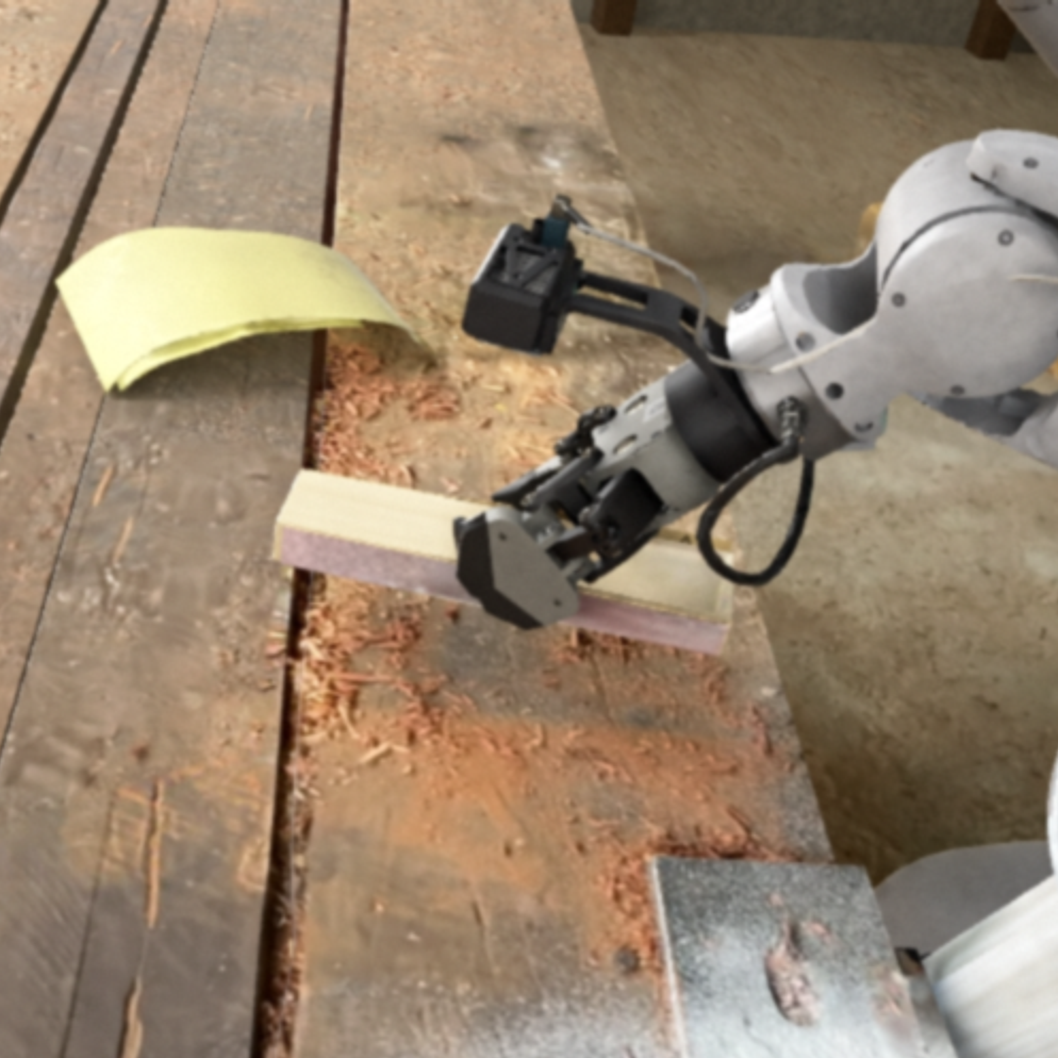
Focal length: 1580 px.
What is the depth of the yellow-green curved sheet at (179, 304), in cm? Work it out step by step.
Physical size ≈ 18.9 cm
Edges: (72, 317), (369, 282)
Size in pixels = √((369 − 72)² + (317 − 282)²) = 299 px
Distance from the camera = focal length × physical size ÷ size in pixels = 1580 × 18.9 ÷ 299 = 99.9 cm
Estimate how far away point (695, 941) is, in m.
0.633
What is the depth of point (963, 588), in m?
2.251
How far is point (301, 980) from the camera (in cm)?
60.2
